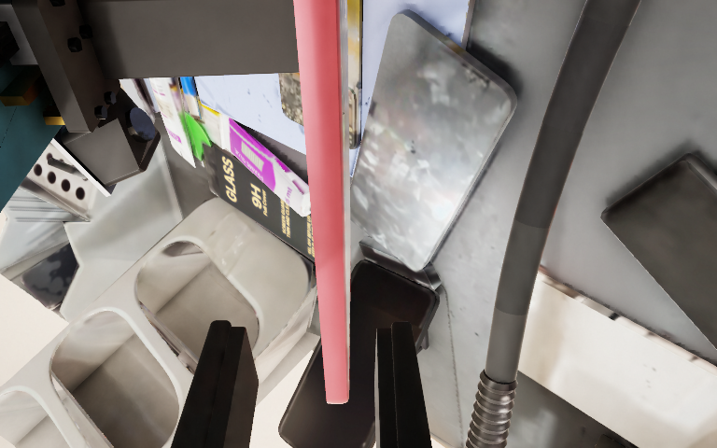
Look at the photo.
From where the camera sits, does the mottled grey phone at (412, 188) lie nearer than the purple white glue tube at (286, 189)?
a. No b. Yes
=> b
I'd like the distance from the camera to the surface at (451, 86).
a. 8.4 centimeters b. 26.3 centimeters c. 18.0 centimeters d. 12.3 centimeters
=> b
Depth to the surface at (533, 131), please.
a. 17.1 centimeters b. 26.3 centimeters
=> b
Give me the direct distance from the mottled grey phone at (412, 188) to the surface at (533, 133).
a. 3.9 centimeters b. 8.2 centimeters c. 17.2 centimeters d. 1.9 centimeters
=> b
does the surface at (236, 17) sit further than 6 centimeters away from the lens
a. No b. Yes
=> b
